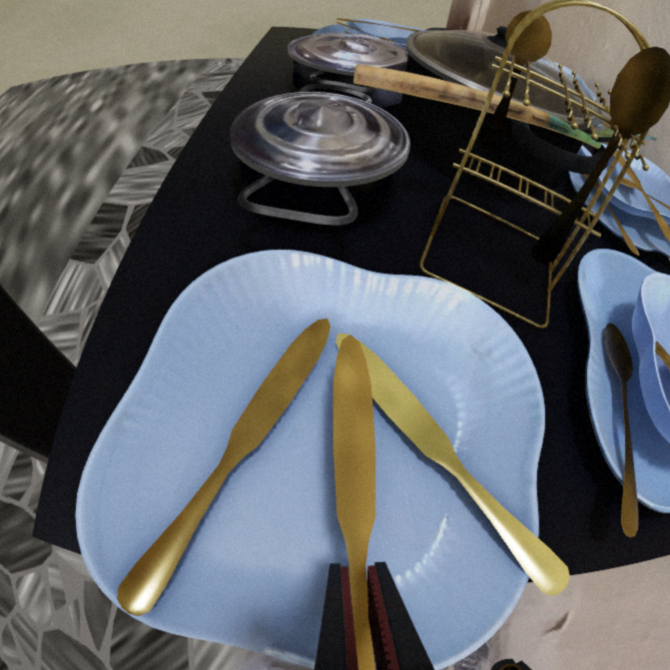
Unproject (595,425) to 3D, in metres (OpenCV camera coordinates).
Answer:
(0.175, 0.063, 0.215)

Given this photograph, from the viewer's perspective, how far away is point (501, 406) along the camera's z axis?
23.4cm

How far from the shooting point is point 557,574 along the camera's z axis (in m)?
0.162

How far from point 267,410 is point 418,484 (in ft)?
0.323

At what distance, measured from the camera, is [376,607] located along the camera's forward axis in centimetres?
11.1

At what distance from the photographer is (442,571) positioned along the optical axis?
185 millimetres

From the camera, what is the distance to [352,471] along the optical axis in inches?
6.65

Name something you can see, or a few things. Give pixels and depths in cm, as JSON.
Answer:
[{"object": "gold knife", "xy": [539, 553], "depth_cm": 17.1}, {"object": "dark gold spoon", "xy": [638, 90], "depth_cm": 14.1}, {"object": "gold cutlery rack", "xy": [627, 155], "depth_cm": 14.0}, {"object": "spatula", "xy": [438, 91], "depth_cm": 24.2}]

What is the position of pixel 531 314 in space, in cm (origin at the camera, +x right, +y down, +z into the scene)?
(16.1, -1.6, 29.0)

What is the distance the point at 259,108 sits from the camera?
0.994 ft

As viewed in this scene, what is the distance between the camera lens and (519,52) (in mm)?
197

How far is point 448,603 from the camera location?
172 millimetres

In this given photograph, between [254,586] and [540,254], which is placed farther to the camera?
[540,254]

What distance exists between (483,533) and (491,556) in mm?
15

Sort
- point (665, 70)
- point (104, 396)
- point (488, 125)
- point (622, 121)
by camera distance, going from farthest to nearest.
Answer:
point (488, 125) > point (104, 396) > point (622, 121) > point (665, 70)

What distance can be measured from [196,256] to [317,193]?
0.106 m

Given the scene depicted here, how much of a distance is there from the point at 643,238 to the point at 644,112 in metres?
0.297

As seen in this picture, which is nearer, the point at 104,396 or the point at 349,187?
the point at 104,396
